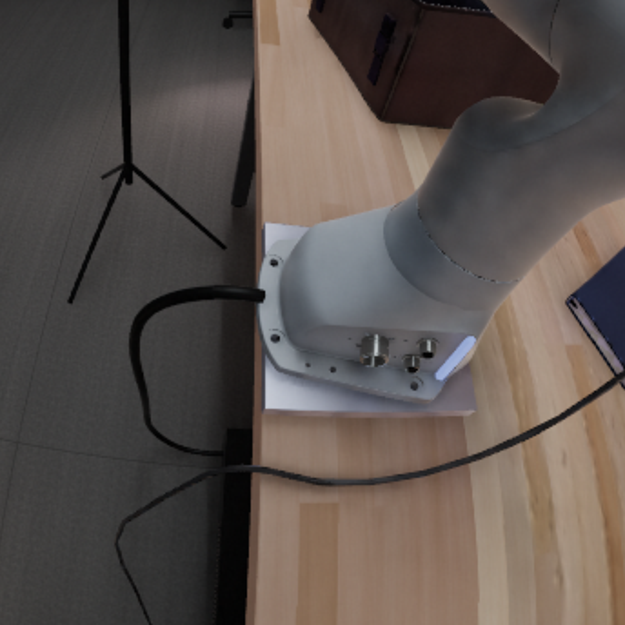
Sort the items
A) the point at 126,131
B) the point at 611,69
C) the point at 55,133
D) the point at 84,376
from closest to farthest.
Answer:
1. the point at 611,69
2. the point at 126,131
3. the point at 84,376
4. the point at 55,133

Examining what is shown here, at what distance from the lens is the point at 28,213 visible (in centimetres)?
131.2

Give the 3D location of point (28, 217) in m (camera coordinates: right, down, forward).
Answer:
(-0.871, -0.279, 1.306)

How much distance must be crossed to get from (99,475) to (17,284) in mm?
593

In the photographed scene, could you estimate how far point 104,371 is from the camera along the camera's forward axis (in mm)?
1160

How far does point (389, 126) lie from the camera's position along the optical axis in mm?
669

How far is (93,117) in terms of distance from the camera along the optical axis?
5.190 feet

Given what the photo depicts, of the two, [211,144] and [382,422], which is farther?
[211,144]

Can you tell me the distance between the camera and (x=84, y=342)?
1.179m

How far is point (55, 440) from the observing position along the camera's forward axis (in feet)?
3.409

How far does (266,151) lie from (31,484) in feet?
3.071

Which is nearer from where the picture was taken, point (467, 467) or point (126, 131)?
point (467, 467)

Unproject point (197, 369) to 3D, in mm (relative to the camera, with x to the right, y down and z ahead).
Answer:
(-292, 151, 1235)

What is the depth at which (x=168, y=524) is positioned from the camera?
40.56 inches

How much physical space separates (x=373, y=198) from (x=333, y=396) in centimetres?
26.7

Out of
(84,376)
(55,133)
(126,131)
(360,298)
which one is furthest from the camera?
(55,133)

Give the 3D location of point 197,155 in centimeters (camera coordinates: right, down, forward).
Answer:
(-39.5, -54.6, 160.7)

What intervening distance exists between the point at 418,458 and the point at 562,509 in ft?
0.587

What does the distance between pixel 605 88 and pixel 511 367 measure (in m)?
0.368

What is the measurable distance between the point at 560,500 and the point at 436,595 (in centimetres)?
16.8

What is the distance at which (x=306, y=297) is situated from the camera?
394 mm

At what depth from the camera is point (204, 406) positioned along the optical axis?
3.919ft

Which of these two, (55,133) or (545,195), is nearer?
(545,195)
